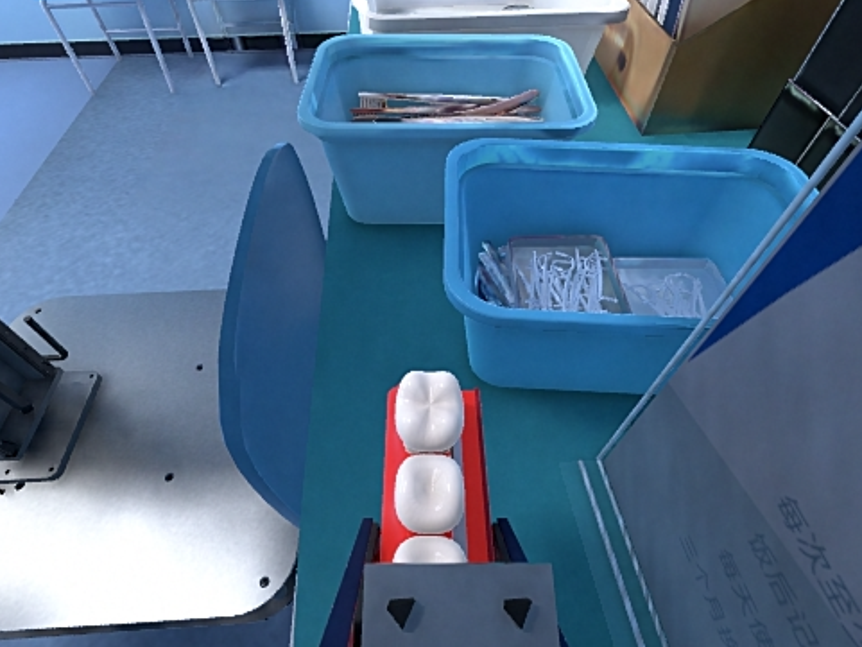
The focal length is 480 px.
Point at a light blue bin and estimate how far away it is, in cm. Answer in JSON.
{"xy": [414, 174], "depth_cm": 39.7}
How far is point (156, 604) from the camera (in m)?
0.583
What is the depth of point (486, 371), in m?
0.328
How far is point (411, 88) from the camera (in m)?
0.475
